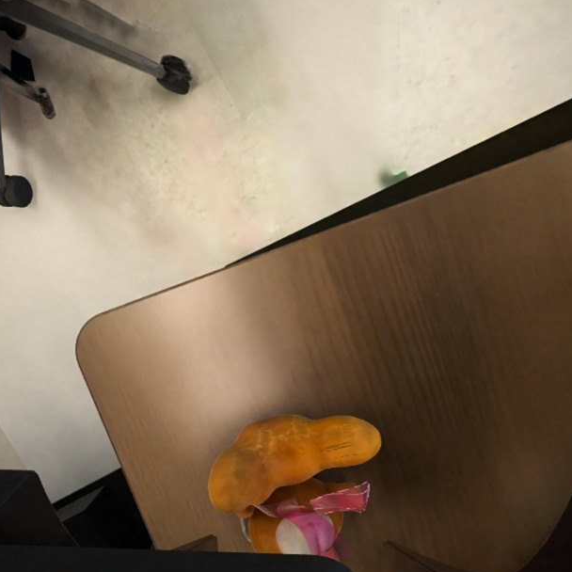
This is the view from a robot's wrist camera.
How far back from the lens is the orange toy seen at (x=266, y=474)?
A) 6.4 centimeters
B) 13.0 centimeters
B
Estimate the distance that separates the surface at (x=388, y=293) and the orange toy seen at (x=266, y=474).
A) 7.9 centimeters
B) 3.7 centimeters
A
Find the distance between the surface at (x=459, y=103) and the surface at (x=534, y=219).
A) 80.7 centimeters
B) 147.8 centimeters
A
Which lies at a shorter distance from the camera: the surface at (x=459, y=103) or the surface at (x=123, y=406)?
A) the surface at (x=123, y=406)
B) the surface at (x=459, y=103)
A
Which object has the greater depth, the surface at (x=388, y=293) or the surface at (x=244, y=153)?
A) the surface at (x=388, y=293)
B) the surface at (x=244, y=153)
B
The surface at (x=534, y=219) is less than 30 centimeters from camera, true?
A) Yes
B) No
A
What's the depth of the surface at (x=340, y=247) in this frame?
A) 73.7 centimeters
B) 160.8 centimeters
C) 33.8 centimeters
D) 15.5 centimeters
D
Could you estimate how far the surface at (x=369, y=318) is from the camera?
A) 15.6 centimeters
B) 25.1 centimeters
A
